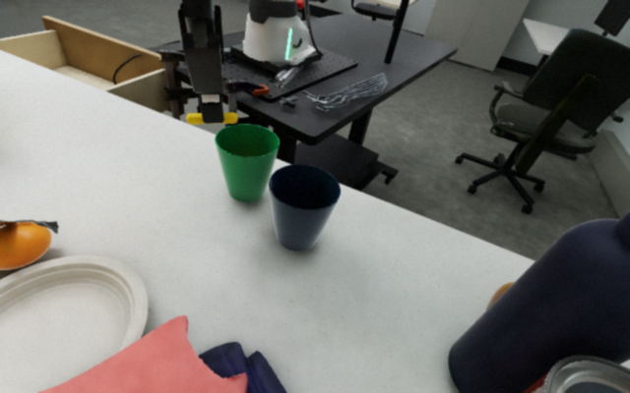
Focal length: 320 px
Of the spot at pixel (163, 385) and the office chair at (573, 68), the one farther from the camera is the office chair at (573, 68).
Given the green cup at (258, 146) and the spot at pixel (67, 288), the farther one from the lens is the green cup at (258, 146).
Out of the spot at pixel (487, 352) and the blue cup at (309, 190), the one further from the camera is the blue cup at (309, 190).
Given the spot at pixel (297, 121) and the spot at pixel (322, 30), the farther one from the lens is the spot at pixel (322, 30).
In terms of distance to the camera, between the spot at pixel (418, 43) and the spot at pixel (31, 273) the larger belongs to the spot at pixel (418, 43).
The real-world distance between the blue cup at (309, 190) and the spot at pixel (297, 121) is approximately 36.9 centimeters.
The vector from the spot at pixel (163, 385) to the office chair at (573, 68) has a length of 186.7 centimeters.
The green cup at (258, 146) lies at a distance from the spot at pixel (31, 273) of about 27.4 centimeters.
